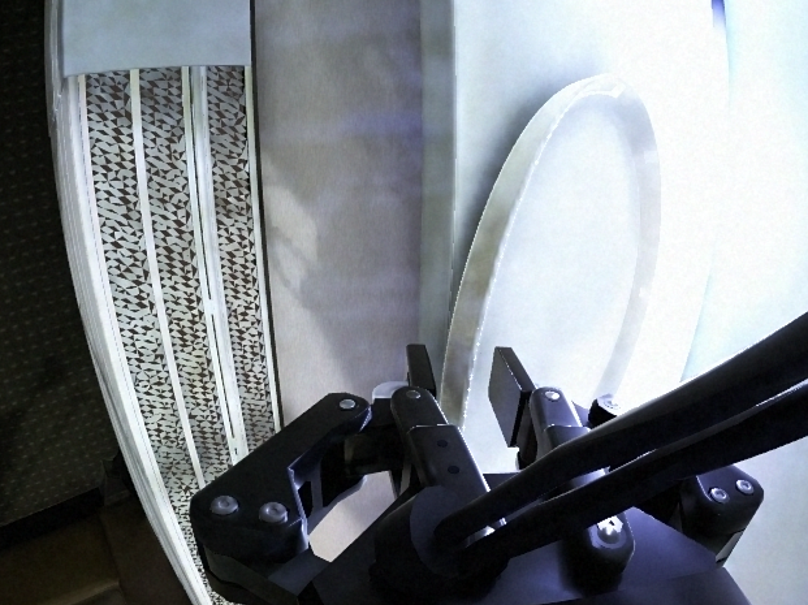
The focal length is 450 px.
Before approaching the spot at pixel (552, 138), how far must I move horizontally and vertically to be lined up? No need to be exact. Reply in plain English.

Move 0.04 metres right and 0.09 metres up to align with the spot at pixel (552, 138).

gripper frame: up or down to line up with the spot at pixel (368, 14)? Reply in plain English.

For pointing at the spot at pixel (368, 14), the required vertical shift in gripper coordinates is up.

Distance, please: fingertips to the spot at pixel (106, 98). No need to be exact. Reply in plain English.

0.23 metres away.

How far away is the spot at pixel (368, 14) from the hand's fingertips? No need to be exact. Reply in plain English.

Around 0.16 metres to the spot at pixel (368, 14).

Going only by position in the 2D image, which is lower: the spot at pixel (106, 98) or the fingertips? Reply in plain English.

The fingertips are lower in the 2D image.

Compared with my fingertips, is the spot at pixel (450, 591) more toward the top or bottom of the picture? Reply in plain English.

The spot at pixel (450, 591) is closer to the bottom edge than the fingertips.

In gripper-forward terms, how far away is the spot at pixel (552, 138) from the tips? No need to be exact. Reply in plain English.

0.04 metres ahead.

